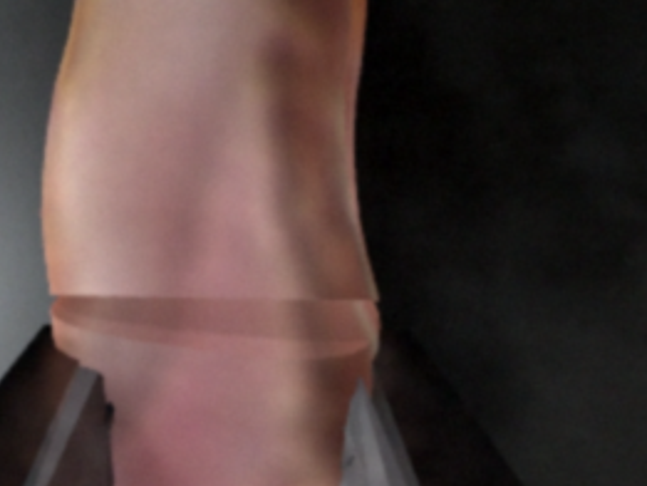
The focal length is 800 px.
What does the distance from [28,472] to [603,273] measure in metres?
0.08

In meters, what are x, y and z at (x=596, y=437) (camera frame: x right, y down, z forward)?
(0.035, 0.025, 0.107)

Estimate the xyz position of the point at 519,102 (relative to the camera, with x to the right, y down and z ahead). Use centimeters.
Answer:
(2.3, -1.6, 9.9)

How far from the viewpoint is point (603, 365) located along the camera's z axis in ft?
0.35

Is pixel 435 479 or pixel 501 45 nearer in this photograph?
pixel 435 479

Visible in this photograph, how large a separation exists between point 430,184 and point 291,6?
45 millimetres

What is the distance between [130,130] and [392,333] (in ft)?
0.09

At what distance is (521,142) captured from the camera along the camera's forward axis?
100 millimetres

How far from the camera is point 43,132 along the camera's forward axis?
0.10 meters

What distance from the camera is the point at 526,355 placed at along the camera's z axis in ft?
0.34

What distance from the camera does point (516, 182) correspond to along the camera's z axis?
101 millimetres

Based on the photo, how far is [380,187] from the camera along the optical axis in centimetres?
9.9

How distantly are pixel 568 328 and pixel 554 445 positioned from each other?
16mm

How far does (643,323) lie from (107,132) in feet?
0.24

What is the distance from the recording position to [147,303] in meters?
0.07

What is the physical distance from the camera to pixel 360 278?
6.2cm

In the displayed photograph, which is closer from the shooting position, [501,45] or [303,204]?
[303,204]

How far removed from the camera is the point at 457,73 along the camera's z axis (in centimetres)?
9.8

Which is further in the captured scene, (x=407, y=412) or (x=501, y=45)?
(x=501, y=45)

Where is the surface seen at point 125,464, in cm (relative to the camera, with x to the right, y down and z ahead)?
(-1.6, 1.8, 6.2)
